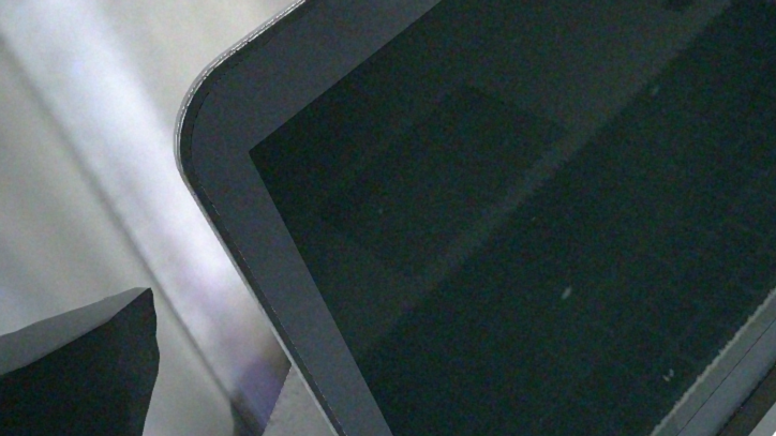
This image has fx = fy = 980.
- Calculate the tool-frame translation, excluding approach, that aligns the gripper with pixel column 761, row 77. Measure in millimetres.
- 63 millimeters to the right; 7 millimeters up
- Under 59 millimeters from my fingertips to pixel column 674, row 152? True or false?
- false
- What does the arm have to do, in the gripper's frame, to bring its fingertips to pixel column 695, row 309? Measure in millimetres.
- 57 millimeters to the right; 53 millimeters down; 123 millimeters forward
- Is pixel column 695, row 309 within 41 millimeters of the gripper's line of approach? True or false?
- false
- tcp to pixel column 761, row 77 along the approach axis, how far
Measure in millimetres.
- 113 millimeters
